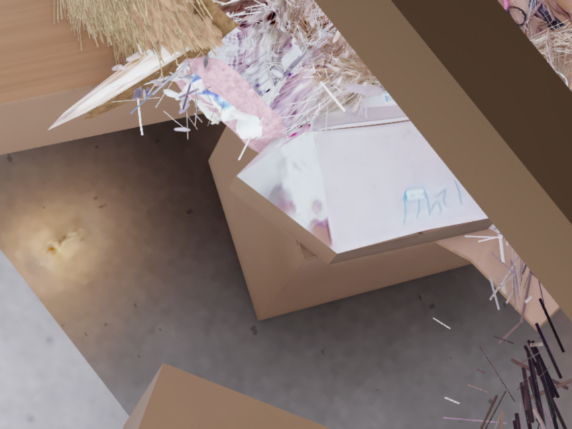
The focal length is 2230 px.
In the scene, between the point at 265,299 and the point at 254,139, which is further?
the point at 265,299

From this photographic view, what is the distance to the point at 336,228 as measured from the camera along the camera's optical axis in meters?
4.214

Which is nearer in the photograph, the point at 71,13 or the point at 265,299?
the point at 71,13

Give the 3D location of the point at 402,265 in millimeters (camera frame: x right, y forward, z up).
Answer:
(244, 4654, -106)

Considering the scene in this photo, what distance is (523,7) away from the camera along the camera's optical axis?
14.769ft

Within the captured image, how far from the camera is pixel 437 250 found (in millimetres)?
4614

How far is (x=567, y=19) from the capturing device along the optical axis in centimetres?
451.3

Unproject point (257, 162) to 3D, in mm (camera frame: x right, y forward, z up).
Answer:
(-55, 4225, 99)

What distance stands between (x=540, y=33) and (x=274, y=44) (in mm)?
573

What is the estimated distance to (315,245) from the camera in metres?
4.240

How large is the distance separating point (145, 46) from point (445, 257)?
88.6cm

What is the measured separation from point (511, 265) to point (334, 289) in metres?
0.492

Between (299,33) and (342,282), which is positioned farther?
(342,282)

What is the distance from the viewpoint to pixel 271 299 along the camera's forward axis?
4.608 metres

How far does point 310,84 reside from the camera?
13.977ft

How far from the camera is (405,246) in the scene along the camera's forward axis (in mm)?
4305

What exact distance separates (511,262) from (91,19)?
0.939 meters

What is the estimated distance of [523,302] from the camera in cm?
432.7

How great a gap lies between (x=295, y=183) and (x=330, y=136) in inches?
4.69

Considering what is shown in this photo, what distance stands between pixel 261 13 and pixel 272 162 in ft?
0.950

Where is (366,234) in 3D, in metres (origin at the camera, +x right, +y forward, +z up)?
(0.152, 4.219, -0.037)
